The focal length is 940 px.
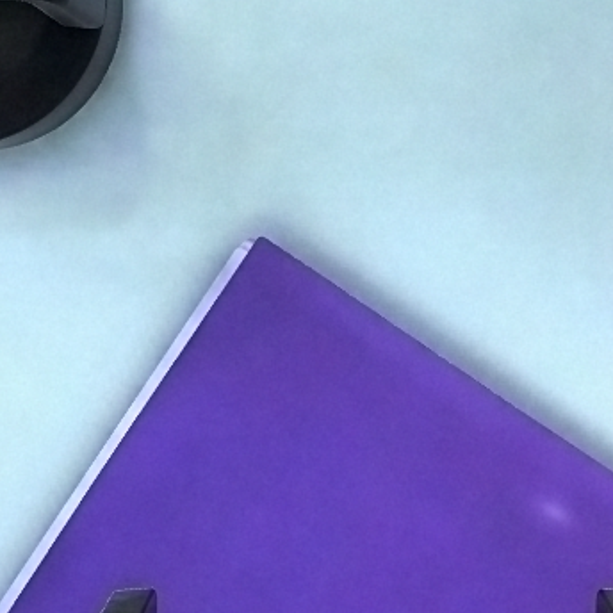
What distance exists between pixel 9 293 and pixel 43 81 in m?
0.059

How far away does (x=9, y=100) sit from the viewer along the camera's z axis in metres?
0.223

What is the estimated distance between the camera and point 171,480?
24.1 cm

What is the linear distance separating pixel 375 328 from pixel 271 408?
0.033 meters

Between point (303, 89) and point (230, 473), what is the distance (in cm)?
9.9

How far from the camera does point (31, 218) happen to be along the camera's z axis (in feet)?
0.813

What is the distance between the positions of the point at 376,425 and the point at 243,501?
3.9 centimetres

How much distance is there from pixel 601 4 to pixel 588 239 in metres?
0.061

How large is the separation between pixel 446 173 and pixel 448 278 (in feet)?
0.090

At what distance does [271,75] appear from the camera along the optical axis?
23.9cm

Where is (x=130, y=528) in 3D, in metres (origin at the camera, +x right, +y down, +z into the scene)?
(-0.044, 0.055, 0.243)

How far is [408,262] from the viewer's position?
24.3cm

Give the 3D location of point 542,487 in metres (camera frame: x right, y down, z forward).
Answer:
(0.059, 0.044, 0.235)

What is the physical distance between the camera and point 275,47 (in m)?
0.238

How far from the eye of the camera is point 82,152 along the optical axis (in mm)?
245

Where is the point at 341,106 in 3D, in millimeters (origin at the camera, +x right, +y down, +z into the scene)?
(9, -52, 239)

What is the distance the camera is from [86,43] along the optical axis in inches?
8.81

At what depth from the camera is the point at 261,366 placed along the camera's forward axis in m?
0.236
